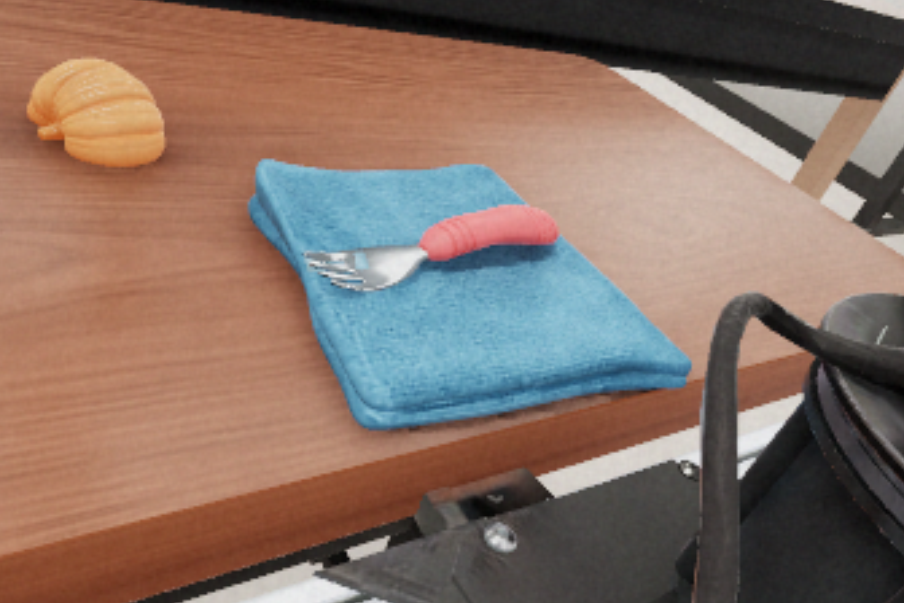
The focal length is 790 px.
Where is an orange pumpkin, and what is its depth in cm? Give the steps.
Location: (73, 92)
Edges: (27, 113), (161, 113)
Apparent size = 161 - 27 = 134 px
Real size: about 5.6 cm
Depth = focal length * real size / apparent size = 790 * 5.6 / 134 = 33.0 cm
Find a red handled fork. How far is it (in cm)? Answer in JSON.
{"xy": [450, 230], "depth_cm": 31.3}
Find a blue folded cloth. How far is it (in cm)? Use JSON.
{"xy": [404, 375], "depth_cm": 25.6}
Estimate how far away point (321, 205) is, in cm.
32.9
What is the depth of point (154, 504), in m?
0.203
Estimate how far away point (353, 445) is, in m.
0.241
